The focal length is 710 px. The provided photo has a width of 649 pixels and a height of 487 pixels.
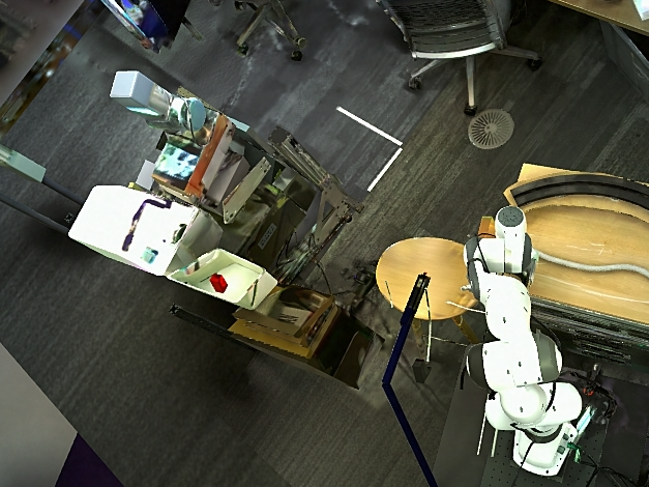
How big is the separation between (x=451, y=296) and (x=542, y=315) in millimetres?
348

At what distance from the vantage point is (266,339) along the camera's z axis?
2.890 m

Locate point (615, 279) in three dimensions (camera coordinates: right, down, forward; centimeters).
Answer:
(90.7, 11.1, 222.6)

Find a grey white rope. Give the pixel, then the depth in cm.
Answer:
[567,263], 228.3 cm

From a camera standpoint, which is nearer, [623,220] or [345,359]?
[623,220]

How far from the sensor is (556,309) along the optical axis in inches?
91.56

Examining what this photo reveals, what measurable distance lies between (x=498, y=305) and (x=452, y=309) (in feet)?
2.680

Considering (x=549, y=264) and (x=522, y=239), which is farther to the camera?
(x=549, y=264)

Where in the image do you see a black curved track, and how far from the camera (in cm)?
(587, 193), 228.9 cm

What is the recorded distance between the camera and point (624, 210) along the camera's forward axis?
2236mm

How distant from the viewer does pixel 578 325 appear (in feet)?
7.347

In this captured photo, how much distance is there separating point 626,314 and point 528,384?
65.7 cm

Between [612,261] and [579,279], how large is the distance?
0.374ft

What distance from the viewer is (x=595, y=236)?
229.6 cm

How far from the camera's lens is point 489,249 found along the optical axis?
6.452ft

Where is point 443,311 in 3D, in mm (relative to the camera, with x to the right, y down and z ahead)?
(421, 240, 2528)

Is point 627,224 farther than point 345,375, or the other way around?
point 345,375

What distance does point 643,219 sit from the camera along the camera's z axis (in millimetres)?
2207

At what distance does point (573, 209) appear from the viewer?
7.727ft

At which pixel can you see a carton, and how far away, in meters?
[307,333], 2.755 meters
